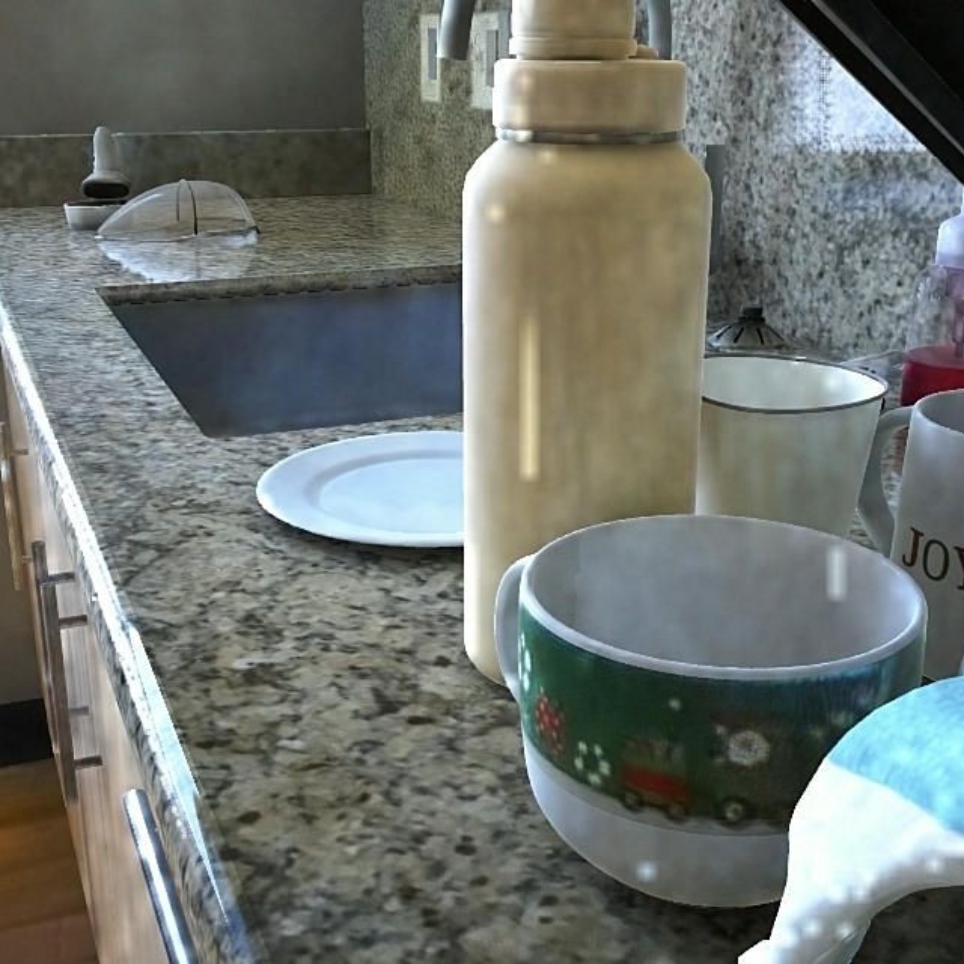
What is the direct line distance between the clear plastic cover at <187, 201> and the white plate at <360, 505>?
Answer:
1008 millimetres.
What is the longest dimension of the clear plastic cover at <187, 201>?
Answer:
164 millimetres.
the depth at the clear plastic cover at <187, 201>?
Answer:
1607 millimetres.
